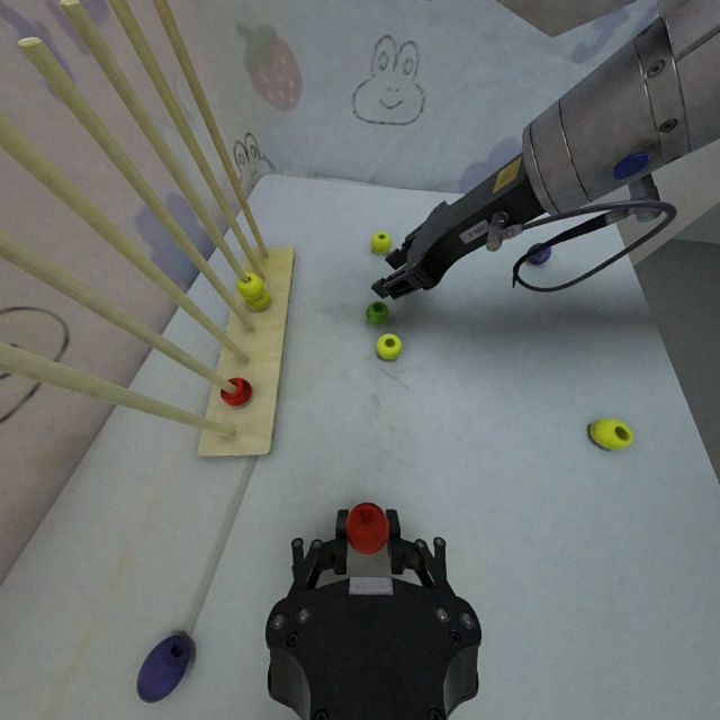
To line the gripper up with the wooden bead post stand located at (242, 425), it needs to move 12.0 cm to the left.
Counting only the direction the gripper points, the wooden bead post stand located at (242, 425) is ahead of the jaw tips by 7.3 cm.
